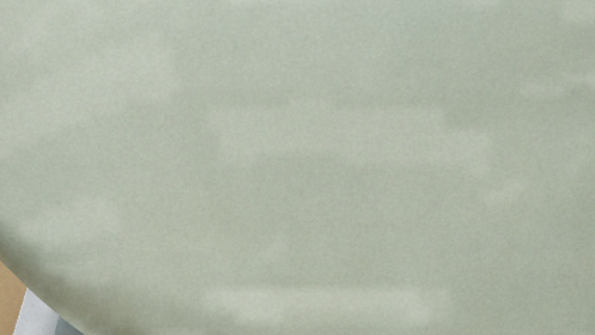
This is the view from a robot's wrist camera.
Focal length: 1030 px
**What's the camera depth reading for point (52, 182)? Round it.**
Close to 0.08 m.

**Along the viewing direction, how far away is point (505, 268)? Round it.**
About 0.07 m.

**How far away does point (128, 195) sit from the point where this was shot? Round it.**
Maybe 0.08 m.

